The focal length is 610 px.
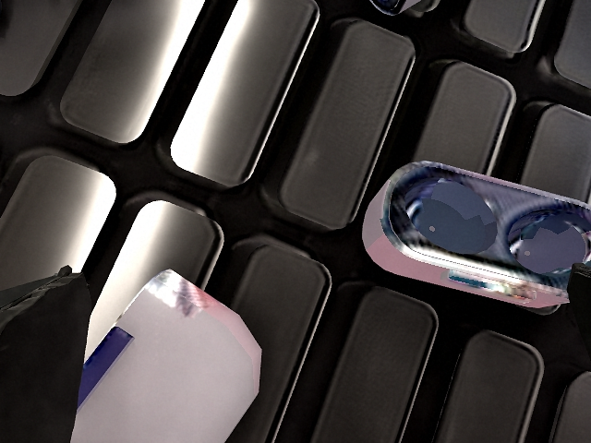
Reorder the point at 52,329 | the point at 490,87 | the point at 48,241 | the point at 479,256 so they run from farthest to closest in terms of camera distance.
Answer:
the point at 490,87, the point at 48,241, the point at 479,256, the point at 52,329

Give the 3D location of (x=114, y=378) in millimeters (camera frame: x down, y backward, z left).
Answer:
(33, -129, 38)

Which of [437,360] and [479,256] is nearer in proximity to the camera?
[479,256]

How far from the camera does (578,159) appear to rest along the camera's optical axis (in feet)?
0.596

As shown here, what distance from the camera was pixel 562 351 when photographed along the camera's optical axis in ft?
0.584

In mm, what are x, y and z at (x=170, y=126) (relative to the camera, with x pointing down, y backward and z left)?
(-27, -172, 35)

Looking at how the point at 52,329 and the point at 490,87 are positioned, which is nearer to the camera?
the point at 52,329

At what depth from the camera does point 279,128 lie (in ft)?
0.578

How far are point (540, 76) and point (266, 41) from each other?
0.283 ft

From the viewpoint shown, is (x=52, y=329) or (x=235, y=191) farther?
(x=235, y=191)

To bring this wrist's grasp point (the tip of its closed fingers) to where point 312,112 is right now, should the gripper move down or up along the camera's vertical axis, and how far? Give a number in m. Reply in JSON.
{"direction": "up", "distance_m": 0.041}

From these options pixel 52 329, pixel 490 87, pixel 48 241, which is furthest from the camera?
pixel 490 87

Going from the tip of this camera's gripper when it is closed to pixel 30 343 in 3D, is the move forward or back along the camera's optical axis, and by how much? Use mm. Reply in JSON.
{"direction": "back", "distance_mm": 27}

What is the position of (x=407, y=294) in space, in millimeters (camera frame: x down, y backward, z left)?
(21, -174, -32)

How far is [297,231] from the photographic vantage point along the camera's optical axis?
172 mm

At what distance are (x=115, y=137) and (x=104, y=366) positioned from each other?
65 mm

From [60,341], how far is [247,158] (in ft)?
0.299

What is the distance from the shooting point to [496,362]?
167 mm

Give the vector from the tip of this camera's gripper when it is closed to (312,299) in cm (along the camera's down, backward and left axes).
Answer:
(1.1, -6.1, 0.1)

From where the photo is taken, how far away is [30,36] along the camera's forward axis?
0.545 feet

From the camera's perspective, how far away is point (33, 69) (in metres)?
0.164

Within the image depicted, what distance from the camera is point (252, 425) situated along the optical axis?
15.5 cm

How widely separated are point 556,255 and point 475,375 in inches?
1.60

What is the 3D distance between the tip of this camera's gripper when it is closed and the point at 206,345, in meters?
0.042

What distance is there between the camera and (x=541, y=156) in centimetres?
18.0

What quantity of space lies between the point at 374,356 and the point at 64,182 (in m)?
0.094

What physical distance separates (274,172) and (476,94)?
6.4 cm
